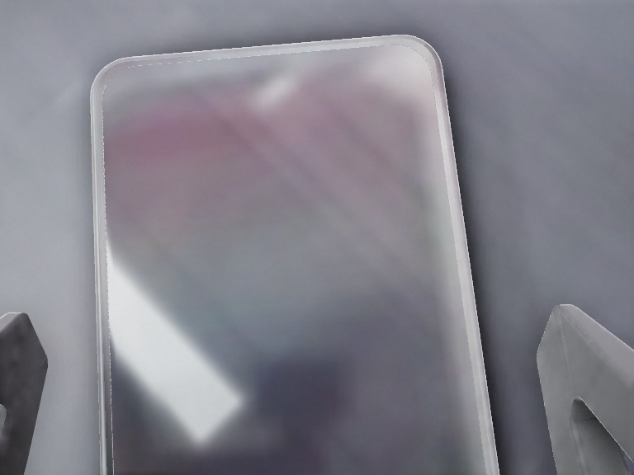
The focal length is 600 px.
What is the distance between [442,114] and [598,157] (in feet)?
0.14

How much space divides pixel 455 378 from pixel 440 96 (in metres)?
0.06

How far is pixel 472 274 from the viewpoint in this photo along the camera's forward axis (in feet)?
0.45

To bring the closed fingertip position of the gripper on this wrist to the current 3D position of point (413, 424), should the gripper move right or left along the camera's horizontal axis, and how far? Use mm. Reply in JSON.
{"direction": "right", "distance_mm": 24}

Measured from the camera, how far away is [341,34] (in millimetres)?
148

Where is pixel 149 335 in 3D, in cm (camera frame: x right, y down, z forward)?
(-3.4, 2.0, 12.3)

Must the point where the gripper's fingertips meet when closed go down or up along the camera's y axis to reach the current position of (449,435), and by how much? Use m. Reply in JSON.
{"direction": "down", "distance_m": 0.023}

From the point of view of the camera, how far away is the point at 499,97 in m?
0.14

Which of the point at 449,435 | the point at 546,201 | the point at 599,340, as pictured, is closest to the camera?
the point at 599,340

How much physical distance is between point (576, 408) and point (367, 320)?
0.144ft

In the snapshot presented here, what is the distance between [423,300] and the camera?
124 millimetres

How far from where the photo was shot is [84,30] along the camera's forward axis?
0.485 ft

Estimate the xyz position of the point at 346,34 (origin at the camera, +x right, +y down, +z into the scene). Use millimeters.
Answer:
(7, -50, 148)

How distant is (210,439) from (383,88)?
0.08 m

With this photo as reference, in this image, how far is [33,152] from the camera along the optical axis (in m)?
0.14

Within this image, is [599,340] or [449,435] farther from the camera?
[449,435]

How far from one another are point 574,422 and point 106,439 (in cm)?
8.7

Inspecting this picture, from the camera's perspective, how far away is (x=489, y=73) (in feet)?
0.48

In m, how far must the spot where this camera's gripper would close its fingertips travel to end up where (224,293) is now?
0.03

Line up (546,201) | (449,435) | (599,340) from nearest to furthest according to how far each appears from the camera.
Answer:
(599,340) → (449,435) → (546,201)

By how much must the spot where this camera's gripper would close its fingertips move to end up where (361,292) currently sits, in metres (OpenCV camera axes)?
(0.014, -0.005, 0.020)

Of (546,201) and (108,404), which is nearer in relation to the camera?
(108,404)

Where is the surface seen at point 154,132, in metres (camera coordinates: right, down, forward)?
(-0.035, -0.023, 0.131)

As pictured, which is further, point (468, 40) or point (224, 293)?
point (468, 40)

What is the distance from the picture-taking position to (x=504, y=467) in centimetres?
13.0

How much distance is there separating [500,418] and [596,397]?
0.05 meters

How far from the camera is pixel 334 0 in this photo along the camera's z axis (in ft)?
0.49
